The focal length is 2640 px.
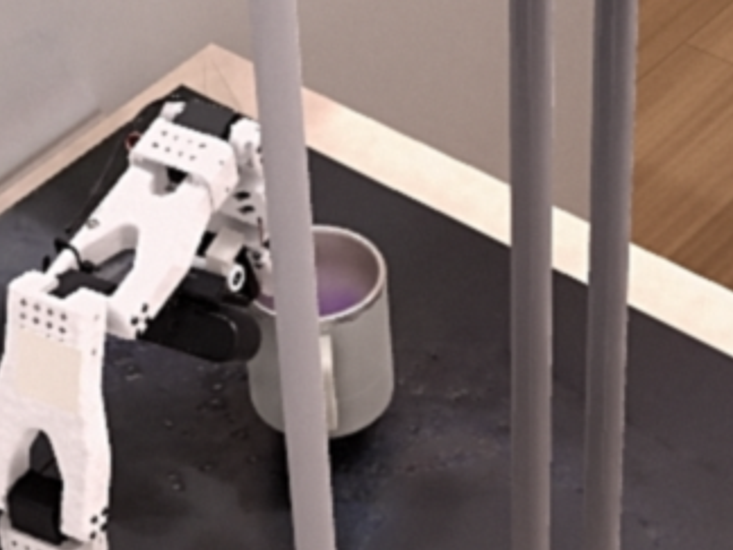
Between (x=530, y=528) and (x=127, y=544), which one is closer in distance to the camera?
(x=530, y=528)

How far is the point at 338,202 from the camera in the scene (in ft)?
6.04

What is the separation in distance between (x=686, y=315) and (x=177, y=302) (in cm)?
38.2

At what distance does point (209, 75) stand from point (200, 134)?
498mm

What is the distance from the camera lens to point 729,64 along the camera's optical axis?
3166 millimetres

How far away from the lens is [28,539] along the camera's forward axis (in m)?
1.45

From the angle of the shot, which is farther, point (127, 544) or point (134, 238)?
point (127, 544)

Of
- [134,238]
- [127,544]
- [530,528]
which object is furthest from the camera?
[127,544]

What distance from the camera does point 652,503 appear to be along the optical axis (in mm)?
1610

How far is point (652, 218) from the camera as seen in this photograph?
2957 mm

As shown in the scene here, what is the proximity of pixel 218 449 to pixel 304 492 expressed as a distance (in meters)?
0.79

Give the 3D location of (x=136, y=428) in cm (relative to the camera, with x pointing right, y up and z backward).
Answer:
(-14.6, -9.8, -167.9)

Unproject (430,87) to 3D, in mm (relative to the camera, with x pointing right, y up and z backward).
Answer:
(55, 161, -2263)

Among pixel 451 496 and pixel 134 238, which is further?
pixel 451 496

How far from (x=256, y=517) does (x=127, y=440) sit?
0.11 m

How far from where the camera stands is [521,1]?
0.68 m

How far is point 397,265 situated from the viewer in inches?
70.35

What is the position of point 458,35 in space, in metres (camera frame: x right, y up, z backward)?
(0.079, 0.205, -2.263)

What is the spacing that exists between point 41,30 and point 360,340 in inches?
15.46

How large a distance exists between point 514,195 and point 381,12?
145.2 centimetres

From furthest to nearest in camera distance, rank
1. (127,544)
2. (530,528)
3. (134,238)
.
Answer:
(127,544) > (134,238) > (530,528)

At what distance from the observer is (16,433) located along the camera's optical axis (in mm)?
1418

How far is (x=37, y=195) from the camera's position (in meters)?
1.86
